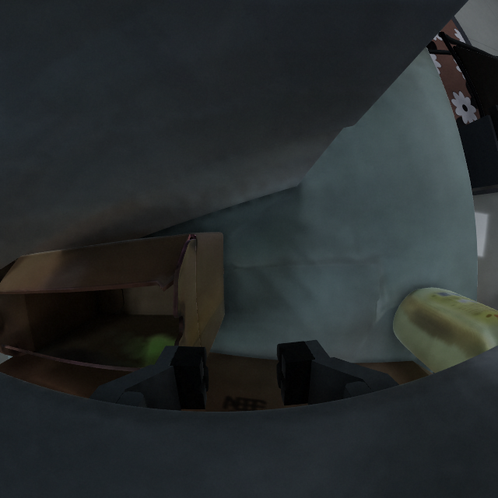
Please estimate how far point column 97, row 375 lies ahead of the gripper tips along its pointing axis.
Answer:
About 137 mm, forward only.
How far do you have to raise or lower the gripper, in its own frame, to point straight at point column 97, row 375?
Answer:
The gripper's vertical error to point column 97, row 375, expressed in its own frame, is 110 mm down.
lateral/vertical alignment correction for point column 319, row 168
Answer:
About 107 mm to the right and 131 mm up.
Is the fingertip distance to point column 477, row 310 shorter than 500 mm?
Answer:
yes
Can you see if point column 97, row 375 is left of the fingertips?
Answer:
yes
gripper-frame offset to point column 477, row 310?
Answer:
The fingertips will meet point column 477, row 310 after a gripper-frame move of 259 mm to the right, 34 mm down and 87 mm forward.
